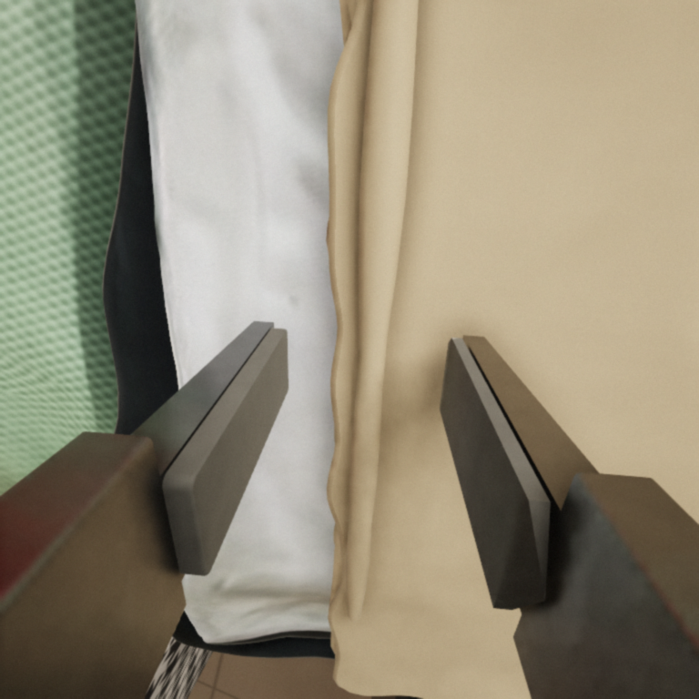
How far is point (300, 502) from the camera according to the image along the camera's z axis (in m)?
0.121

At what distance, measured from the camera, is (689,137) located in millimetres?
64

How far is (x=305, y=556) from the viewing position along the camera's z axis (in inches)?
5.28

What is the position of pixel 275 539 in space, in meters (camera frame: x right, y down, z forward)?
(-0.025, 0.064, 0.127)

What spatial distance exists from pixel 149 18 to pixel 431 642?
192 millimetres

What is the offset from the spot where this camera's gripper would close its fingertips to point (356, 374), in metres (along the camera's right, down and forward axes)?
(-0.002, 0.003, 0.010)

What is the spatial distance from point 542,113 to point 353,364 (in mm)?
59

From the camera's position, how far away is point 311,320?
0.330 ft

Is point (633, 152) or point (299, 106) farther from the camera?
point (299, 106)

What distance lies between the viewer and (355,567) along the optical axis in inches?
4.19

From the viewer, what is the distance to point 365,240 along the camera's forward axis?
7.0 cm

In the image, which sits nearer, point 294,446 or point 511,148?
point 511,148

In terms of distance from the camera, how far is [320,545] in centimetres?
13.2

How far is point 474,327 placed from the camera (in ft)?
0.263

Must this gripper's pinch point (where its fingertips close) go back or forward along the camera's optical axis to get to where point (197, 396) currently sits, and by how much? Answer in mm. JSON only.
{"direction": "back", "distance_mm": 28}

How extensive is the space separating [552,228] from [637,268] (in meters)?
0.020

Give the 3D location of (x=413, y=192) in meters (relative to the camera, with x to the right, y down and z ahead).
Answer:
(0.012, -0.030, 0.071)

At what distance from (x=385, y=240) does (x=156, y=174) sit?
6.4cm

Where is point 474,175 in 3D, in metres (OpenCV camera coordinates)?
(0.023, -0.032, 0.069)

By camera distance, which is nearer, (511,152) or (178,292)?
(511,152)

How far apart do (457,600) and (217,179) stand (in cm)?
13.8

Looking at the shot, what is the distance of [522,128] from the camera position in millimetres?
65

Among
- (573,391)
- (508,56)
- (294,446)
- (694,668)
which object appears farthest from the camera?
(294,446)

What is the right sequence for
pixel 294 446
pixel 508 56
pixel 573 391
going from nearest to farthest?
1. pixel 508 56
2. pixel 573 391
3. pixel 294 446

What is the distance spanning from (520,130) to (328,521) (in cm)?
12.0

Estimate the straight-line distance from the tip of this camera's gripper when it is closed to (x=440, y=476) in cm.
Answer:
4.3

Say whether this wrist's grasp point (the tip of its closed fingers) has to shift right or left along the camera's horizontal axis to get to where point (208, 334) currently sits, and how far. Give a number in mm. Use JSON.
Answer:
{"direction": "left", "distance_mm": 40}
